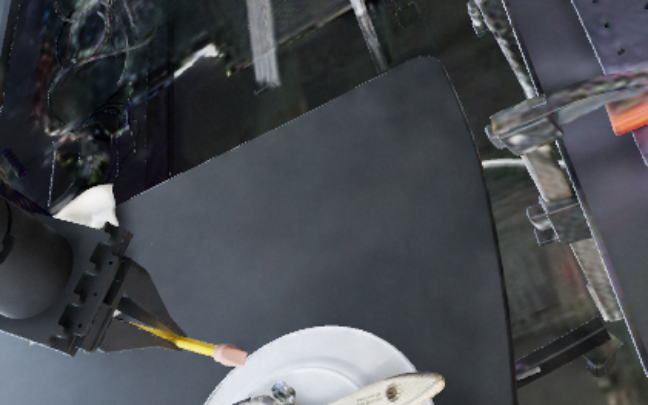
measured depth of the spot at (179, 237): 80.3 centimetres
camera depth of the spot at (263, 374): 56.6 centimetres
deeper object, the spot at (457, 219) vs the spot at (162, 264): The spot at (162, 264)
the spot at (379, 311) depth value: 64.1 centimetres
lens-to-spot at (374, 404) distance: 49.7 centimetres
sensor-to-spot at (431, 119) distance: 71.9 centimetres
